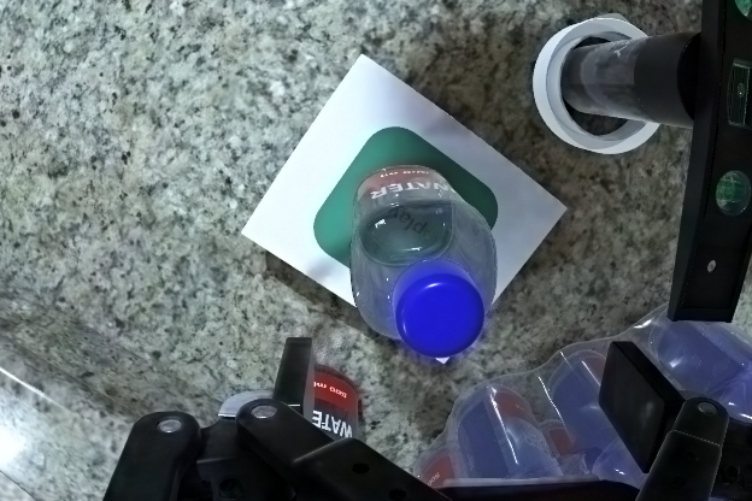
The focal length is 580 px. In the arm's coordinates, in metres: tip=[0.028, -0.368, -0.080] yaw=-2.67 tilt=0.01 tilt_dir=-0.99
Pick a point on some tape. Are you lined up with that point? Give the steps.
Tape: at (554, 65)
Spot straight below the gripper: (448, 325)
Offset right in the image ≈ 0.101 m
Offset up in the image ≈ 0.103 m
Image right, in the arm's axes = (cos(yaw), sin(yaw)) = (cos(-2.67), sin(-2.67)) = (-0.891, -0.454)
Image up, in the arm's axes = (-sin(yaw), cos(yaw)) = (0.454, -0.891)
Move = offset right · image right + offset up · image up = 0.101 · (-0.891, -0.454) + 0.103 · (0.454, -0.891) = (-0.043, -0.138) m
Target = tip + move = (0.028, -0.368) + (-0.043, -0.138) = (-0.015, -0.506) m
Length of the move = √((-0.043)² + (-0.138)²) = 0.145 m
Lined up (within 0.02 m)? 0.145 ≥ 0.02, so no
